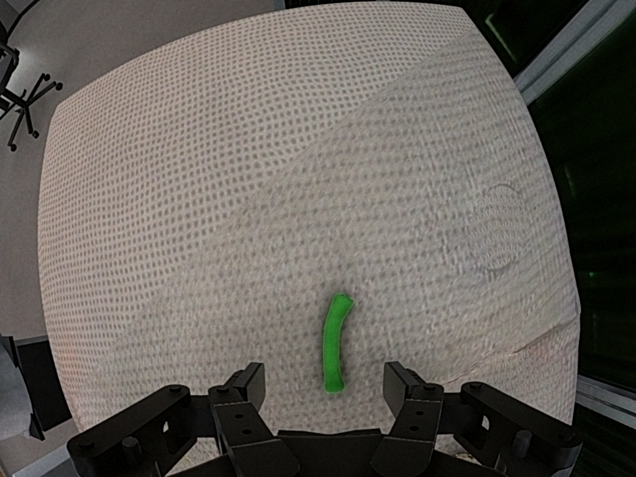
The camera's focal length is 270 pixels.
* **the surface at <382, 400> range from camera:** 7.9 inches
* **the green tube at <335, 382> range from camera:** 7.5 inches
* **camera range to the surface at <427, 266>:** 8.4 inches
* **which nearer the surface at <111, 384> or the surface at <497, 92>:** the surface at <111, 384>
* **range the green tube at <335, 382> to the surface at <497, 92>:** 13.4 inches
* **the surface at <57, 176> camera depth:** 9.1 inches
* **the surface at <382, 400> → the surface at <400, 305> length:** 3.3 inches
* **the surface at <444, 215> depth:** 8.6 inches
